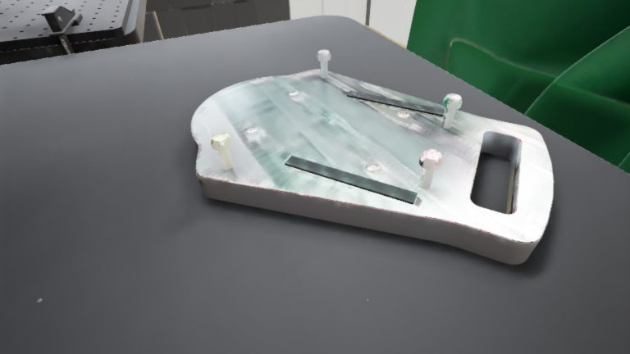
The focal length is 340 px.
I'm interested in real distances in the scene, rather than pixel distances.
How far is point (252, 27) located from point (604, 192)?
48.7 cm

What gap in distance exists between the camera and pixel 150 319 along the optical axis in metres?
0.18

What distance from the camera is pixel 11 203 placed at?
0.24 metres

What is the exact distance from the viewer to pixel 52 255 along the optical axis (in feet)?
0.68

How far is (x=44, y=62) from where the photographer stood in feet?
1.44

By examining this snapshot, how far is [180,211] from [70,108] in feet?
0.71

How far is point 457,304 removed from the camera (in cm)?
17.8

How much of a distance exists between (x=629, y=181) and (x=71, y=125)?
18.53 inches

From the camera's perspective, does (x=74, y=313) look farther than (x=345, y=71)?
No

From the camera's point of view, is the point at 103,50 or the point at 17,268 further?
the point at 103,50

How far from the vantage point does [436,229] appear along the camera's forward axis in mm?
201

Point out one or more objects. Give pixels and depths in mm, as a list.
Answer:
- plate [266,146]: 254 mm

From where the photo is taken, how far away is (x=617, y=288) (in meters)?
0.18

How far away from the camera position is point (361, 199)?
0.687ft

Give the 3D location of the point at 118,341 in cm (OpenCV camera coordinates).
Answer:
(-9.8, 8.2, 16.8)

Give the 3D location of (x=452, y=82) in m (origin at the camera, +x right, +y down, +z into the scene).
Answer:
(0.151, -0.104, 0.372)

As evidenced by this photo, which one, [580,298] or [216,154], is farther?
[216,154]

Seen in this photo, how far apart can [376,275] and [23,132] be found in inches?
13.57
